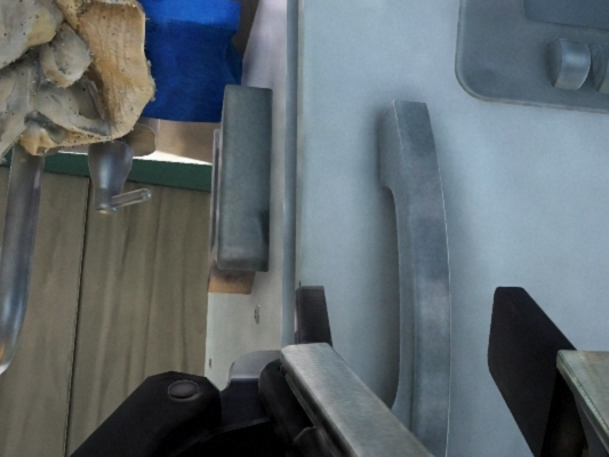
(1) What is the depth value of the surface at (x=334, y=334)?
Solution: ~0.231 metres
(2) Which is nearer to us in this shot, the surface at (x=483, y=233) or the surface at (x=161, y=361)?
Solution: the surface at (x=483, y=233)
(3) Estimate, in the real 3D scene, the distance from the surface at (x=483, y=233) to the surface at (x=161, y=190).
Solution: ~1.545 metres
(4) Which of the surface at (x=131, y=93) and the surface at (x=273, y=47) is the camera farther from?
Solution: the surface at (x=131, y=93)
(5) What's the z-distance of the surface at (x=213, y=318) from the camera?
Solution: ~0.475 metres
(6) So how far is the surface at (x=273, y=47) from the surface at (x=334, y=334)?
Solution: ~0.127 metres
